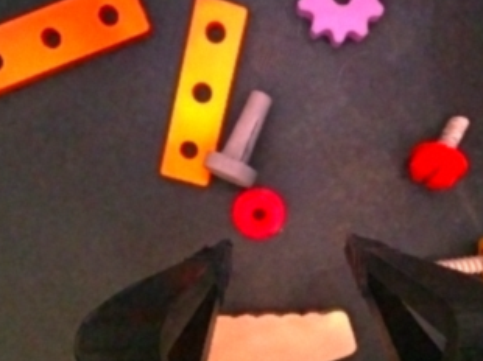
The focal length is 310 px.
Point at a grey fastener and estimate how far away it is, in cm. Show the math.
Pixel: (246, 136)
Opposite edges: (225, 178), (260, 92)
Size in the image = √((260 - 225)² + (178 - 92)²) = 93 px
Actual size ≈ 5.6 cm
Distance from the camera = focal length · actual size / size in the image = 310 · 5.6 / 93 = 18.7 cm
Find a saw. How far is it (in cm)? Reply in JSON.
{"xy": [313, 333], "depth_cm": 22.0}
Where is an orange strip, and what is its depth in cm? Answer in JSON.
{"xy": [25, 42], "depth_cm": 17.8}
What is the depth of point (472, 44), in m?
0.201
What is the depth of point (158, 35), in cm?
18.8
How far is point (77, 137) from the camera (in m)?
0.195
